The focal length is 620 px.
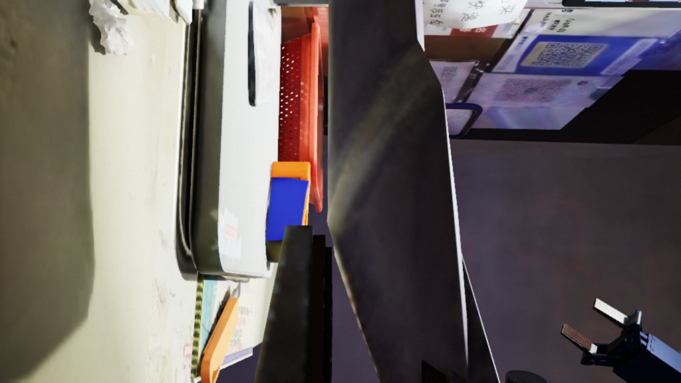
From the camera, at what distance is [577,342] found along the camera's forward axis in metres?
1.04

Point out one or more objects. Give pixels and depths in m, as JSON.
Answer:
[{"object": "orange utility knife", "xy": [213, 344], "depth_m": 0.635}, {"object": "crumpled white paper", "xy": [108, 20], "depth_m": 0.353}, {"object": "flat panel", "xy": [376, 102], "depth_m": 0.102}]

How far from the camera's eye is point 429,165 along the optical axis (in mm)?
86

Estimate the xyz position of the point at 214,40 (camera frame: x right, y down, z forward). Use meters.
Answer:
(-0.117, -0.141, 0.576)

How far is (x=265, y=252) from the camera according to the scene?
0.91 meters

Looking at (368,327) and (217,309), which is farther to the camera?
(217,309)

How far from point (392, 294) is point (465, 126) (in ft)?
5.69

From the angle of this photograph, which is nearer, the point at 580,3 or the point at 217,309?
the point at 217,309

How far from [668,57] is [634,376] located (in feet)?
2.19

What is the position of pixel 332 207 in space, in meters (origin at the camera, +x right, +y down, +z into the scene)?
(-0.001, 0.003, 0.103)

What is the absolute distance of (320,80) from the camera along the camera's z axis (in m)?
1.41

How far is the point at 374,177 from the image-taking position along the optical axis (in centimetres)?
9.2

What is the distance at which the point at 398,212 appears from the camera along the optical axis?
0.09m

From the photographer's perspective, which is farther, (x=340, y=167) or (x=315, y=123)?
(x=315, y=123)

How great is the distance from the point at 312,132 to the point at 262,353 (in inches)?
38.94

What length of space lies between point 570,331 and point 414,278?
41.74 inches

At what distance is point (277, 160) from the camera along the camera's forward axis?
1.10 metres

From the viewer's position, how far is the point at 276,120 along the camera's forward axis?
3.458ft
